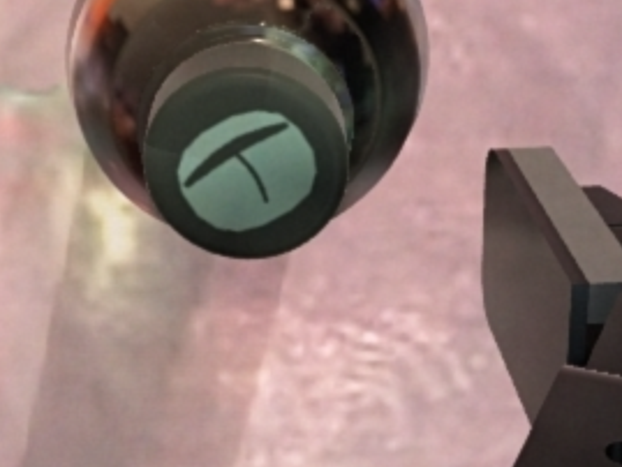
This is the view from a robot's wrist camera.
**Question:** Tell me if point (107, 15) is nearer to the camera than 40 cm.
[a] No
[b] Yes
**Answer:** [b] Yes

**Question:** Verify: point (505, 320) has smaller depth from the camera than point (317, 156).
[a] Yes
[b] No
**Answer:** [a] Yes

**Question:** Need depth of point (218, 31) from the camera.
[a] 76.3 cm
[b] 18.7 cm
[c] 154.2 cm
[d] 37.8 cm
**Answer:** [b] 18.7 cm

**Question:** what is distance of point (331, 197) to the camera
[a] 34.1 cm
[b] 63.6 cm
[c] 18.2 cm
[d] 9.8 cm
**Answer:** [c] 18.2 cm

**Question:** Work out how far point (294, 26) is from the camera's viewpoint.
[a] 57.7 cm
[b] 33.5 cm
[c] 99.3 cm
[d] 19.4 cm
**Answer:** [d] 19.4 cm

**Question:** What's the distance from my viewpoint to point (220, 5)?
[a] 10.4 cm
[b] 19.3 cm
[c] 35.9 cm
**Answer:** [b] 19.3 cm

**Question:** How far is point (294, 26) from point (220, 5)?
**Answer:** 1.2 cm

